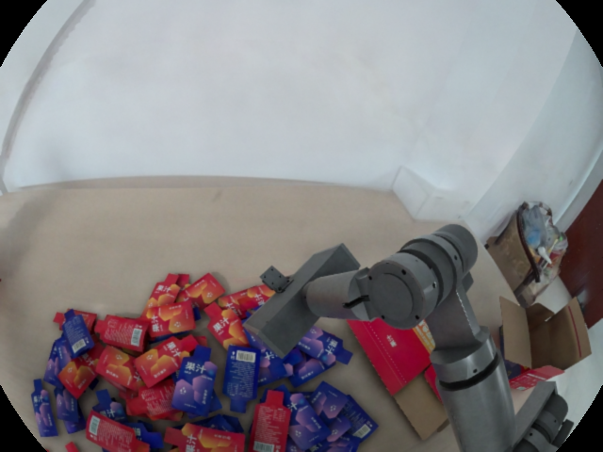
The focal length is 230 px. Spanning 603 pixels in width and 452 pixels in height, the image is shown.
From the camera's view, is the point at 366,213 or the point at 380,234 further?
the point at 366,213

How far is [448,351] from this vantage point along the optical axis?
0.527 feet

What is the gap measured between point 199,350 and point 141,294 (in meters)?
0.215

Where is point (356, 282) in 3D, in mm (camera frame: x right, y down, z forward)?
(46, 47, 190)

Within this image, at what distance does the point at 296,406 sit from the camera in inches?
13.27

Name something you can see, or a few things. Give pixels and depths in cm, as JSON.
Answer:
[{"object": "blue pouch", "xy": [329, 345], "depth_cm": 44.1}, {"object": "cardboard box", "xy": [533, 341], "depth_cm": 46.7}, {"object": "red pouch", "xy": [222, 327], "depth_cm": 42.2}]

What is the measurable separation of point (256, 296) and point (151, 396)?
31.4 cm

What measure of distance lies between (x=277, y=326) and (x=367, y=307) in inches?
4.39

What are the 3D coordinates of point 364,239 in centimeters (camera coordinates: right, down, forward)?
(20.6, 4.5, 75.2)

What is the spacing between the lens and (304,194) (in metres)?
0.863

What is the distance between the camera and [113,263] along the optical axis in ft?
1.559

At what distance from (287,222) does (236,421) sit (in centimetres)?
56.3

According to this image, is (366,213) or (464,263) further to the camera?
(366,213)

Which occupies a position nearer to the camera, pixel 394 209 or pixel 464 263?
pixel 464 263

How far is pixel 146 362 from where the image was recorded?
12.21 inches

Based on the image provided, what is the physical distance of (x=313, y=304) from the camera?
23.5cm

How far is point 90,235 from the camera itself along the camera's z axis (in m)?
0.505

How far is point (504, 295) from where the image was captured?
69.5cm
